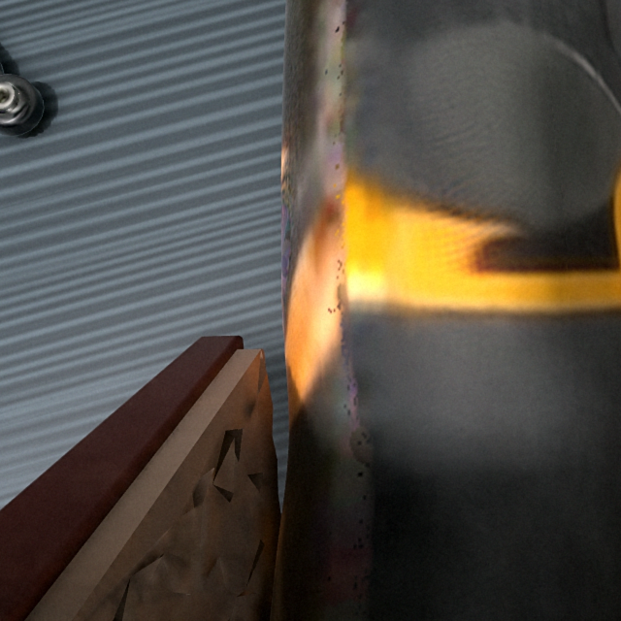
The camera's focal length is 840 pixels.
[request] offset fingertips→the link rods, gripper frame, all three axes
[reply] 2.9 inches to the left, 1.1 inches up and 2.8 inches forward
